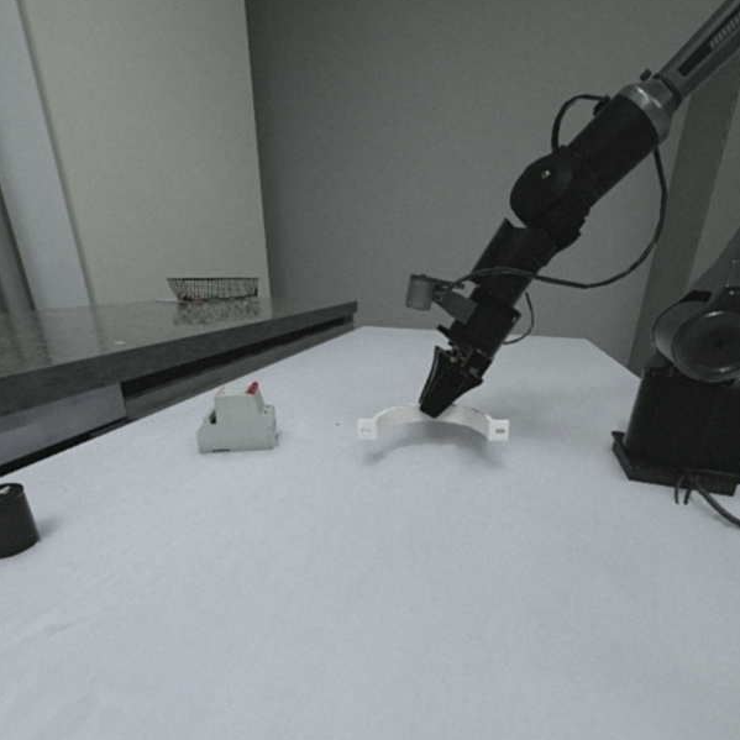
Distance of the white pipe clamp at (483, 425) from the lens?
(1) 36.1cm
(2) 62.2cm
(1) 36.1cm
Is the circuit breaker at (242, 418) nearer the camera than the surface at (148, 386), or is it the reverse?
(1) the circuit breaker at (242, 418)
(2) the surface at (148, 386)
(1) the circuit breaker at (242, 418)
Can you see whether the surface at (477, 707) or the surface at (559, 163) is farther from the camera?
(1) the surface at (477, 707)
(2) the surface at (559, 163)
(2) the surface at (559, 163)
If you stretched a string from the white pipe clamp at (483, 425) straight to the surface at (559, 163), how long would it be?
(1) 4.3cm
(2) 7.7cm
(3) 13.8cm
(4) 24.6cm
(4) 24.6cm
